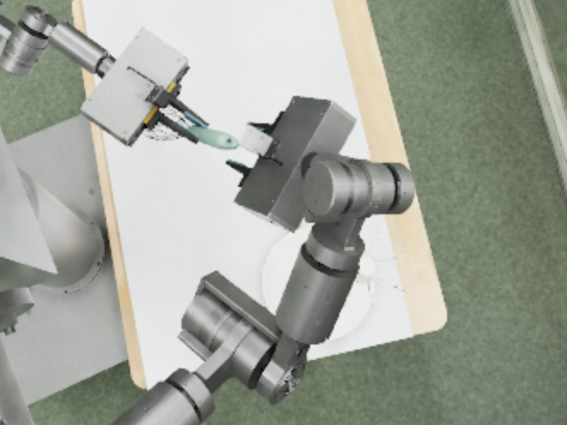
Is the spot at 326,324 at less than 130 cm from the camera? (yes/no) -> yes
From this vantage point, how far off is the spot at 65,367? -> approximately 155.7 cm
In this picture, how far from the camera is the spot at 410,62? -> approximately 217.8 cm
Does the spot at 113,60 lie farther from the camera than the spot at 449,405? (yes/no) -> no
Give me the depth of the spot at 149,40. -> approximately 104.6 cm
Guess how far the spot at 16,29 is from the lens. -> approximately 103.3 cm
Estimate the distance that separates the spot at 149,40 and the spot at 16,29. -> approximately 19.6 cm
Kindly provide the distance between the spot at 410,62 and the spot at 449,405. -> approximately 95.4 cm
